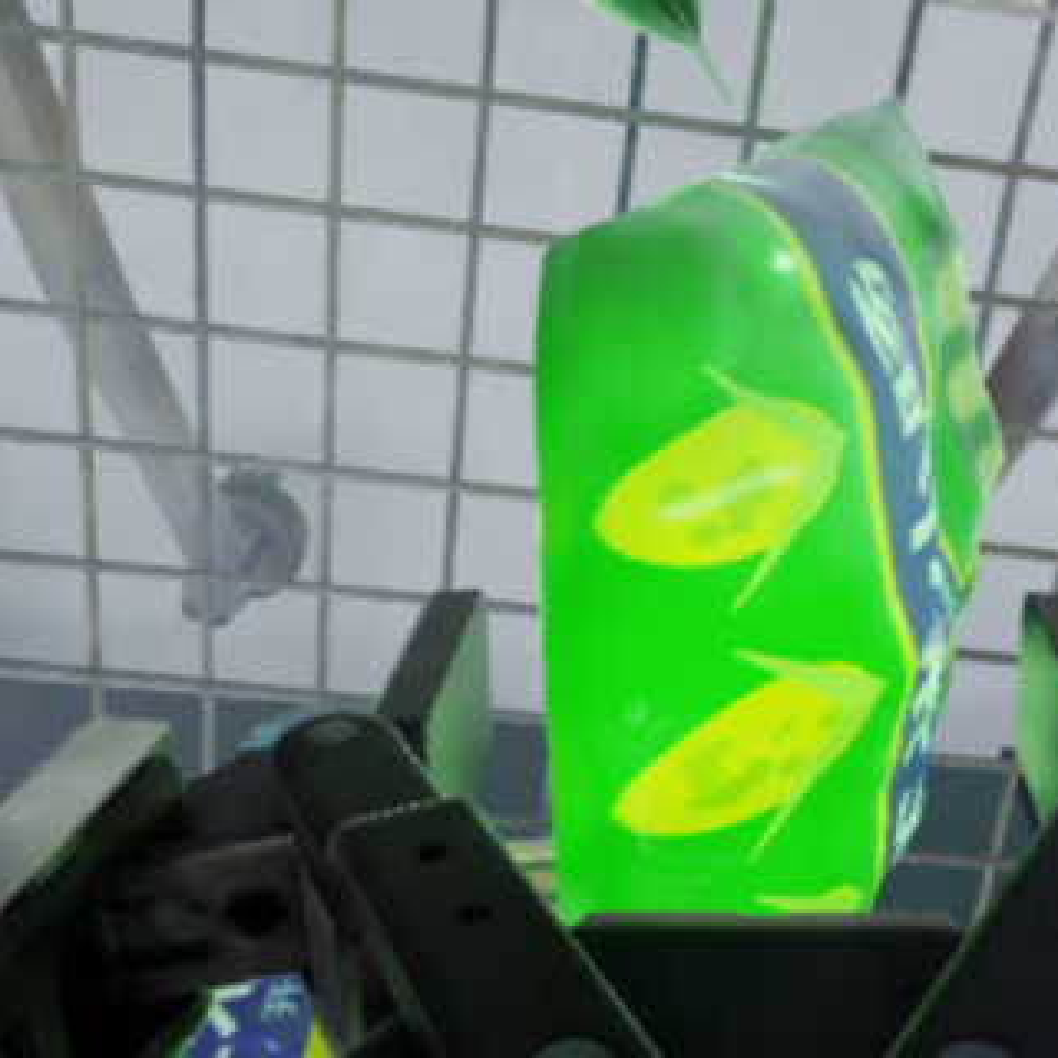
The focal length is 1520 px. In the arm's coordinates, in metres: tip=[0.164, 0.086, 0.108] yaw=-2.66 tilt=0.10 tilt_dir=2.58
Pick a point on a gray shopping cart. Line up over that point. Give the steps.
Gray shopping cart: at (110, 348)
Going straight down, the gripper lands at: (726, 410)
Offset right in the image: about -0.175 m
Offset up in the image: about -0.051 m (measured parallel to the ground, though from here the point appears above the landing spot)
Image right, in the arm's axes = (cos(yaw), sin(yaw)) = (cos(-2.66), sin(-2.66)) = (-0.886, -0.463)
Image up, in the arm's axes = (-sin(yaw), cos(yaw)) = (0.463, -0.886)
Move = offset right * image right + offset up * image up = -0.175 * (-0.886, -0.463) + (-0.051) * (0.463, -0.886) = (0.131, 0.126) m
Target = tip + move = (0.164, 0.086) + (0.131, 0.126) = (0.295, 0.212) m
Length of the move = sqrt(0.131^2 + 0.126^2) = 0.182 m
Already lined up (within 0.02 m)? 0.182 >= 0.02, so no
